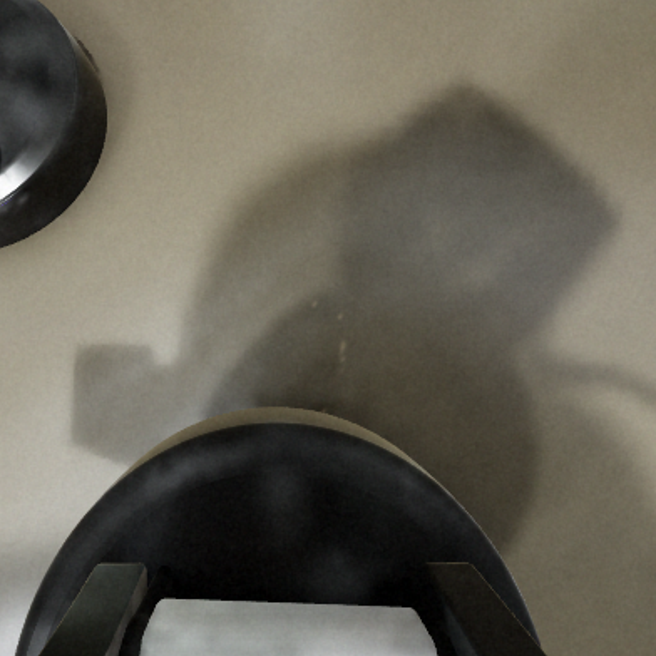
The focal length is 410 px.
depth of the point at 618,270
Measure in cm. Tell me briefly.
Maybe 15.6 centimeters.
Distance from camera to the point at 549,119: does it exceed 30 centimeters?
nope
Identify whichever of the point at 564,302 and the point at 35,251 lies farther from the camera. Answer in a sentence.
The more distant is the point at 564,302.
